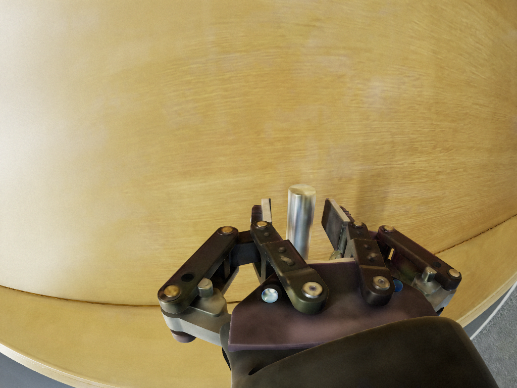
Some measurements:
Operator: For a straight-on approach to the spot at 368,29, what lateral and vertical repositioning does the gripper need first in millimetres?
Robot: Right: 64 millimetres, then up: 150 millimetres.
Operator: how far sideways is the spot at 101,128 from the tool tip
Answer in millimetres.
Robot: Left: 159 millimetres.
Operator: How far must I translate sideways so my jaws align with the spot at 91,283 in millimetres?
Robot: Left: 245 millimetres.
Operator: Up or down, in the image from the gripper's camera, to point the fingers at the spot at 91,283?
Robot: Down.
Operator: how far do the fingers have to go forward to get to the spot at 368,29
Answer in millimetres.
Robot: 31 millimetres.
